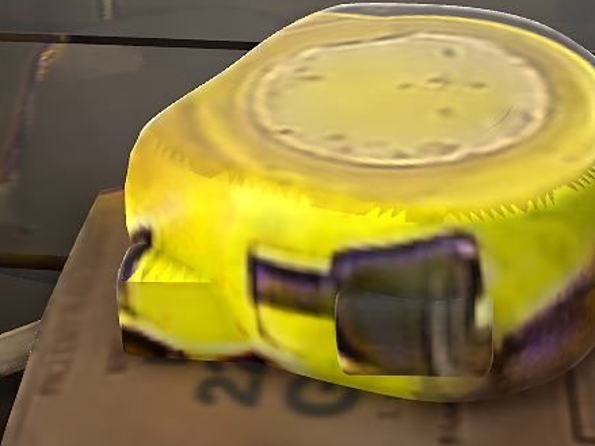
Operator: Find the depth of the yellow tape measure near [469, 166]. [centimeters] Roughly is fine. Leave out the unit.
Robot: 25
Operator: What's the straight distance from the point at [384, 408] over to the yellow tape measure near [469, 166] (centimeters)? Roughly is fine. Leave out the unit.
Robot: 4
Operator: Quick check: how far is the point at [347, 42] from the point at [573, 221] (centimeters)? Roughly is fine. Leave out the unit.
Robot: 6
Operator: If you stretched a string from the point at [414, 163] straight to the point at [503, 415], how long would it be (centimeters)? Roughly is fine. Leave out the unit.
Robot: 4
